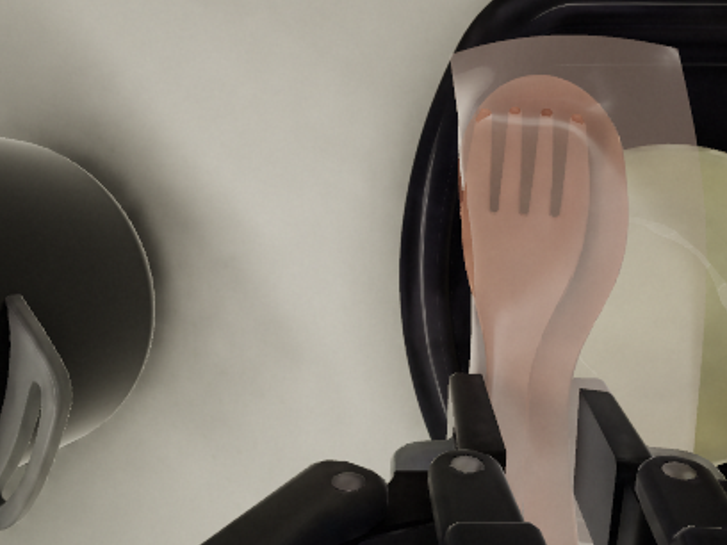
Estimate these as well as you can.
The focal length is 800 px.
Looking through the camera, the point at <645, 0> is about 20.2 centimetres away.
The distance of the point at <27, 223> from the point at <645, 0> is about 17.1 centimetres.
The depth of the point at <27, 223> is 21.6 centimetres.
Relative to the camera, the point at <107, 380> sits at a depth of 24.6 centimetres.
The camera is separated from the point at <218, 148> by 26.8 centimetres.
